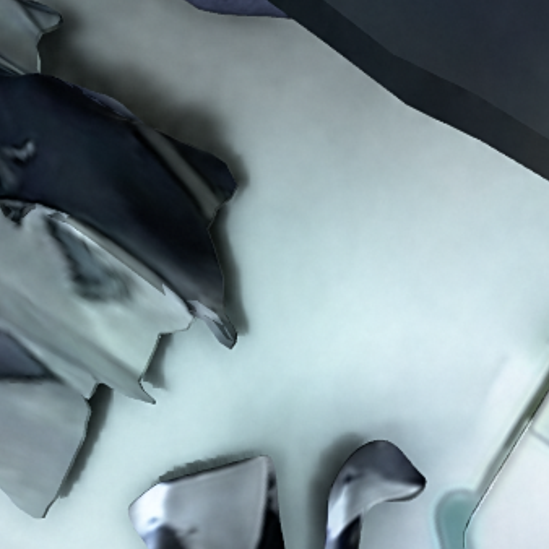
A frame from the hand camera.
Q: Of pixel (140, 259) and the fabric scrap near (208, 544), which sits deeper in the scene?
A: The fabric scrap near (208, 544).
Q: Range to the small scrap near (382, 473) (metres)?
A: 0.169 metres.
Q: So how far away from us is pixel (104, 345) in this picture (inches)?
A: 6.1 inches.
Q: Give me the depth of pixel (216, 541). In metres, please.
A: 0.172 metres.
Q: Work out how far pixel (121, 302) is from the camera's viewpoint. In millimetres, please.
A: 154 millimetres.
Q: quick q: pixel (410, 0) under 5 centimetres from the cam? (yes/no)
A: Yes.
